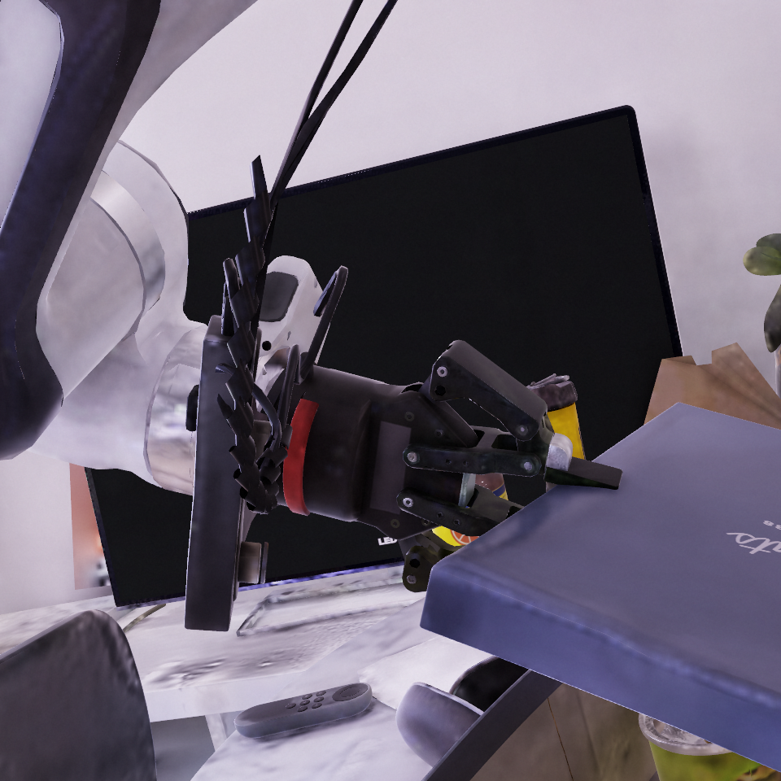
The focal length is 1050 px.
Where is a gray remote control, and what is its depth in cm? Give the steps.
Pixel: (284, 715)
Edges: (235, 726), (372, 695)
Size in pixels = √((372 − 235)² + (726 − 695)²) = 140 px
Actual size ≈ 11.0 cm
Distance = focal length × actual size ÷ size in pixels = 1050 × 11.0 ÷ 140 = 82.5 cm
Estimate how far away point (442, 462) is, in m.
0.516
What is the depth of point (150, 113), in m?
1.768
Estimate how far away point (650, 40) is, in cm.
163.0
